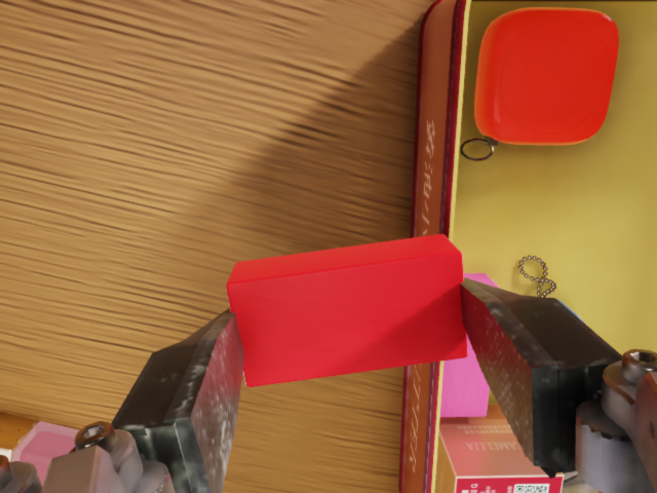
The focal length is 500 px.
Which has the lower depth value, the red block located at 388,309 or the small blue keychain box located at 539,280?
Pretty sure it's the red block.
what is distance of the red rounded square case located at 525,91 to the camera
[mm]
About 175 millimeters.
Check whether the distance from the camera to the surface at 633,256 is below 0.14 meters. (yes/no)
no
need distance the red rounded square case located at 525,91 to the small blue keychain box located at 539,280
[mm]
It comes to 82 millimeters.
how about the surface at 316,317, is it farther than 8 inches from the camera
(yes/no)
no
